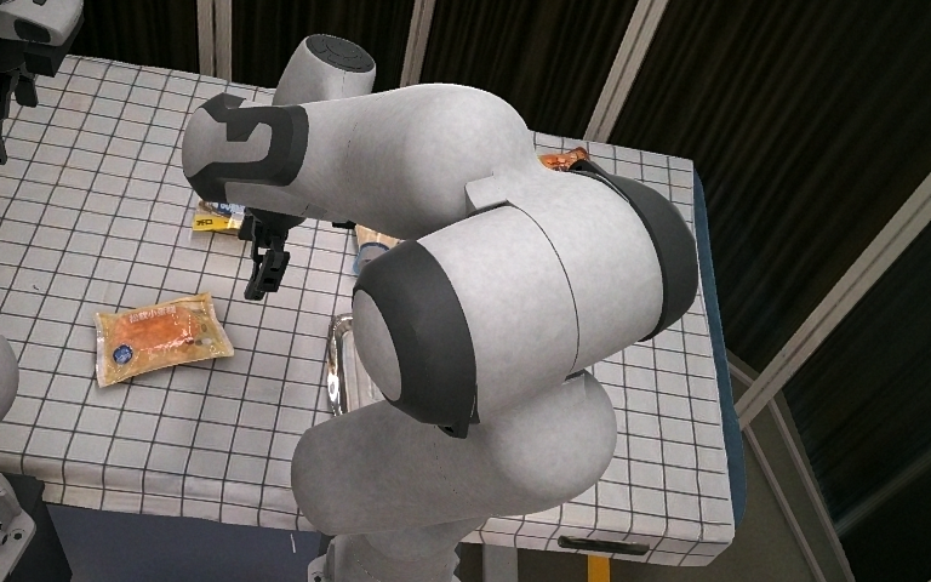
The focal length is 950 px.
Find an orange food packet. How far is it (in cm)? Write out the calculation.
Location: (194, 325)
Edge pixels: (97, 349), (218, 320)
Size in pixels = √((218 − 97)² + (349 − 320)²) = 124 px
Actual size ≈ 15.6 cm
Distance from the camera = focal length × actual size ÷ size in pixels = 950 × 15.6 ÷ 124 = 119.5 cm
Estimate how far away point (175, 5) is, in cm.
186.7
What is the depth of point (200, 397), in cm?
122.6
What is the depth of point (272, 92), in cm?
157.8
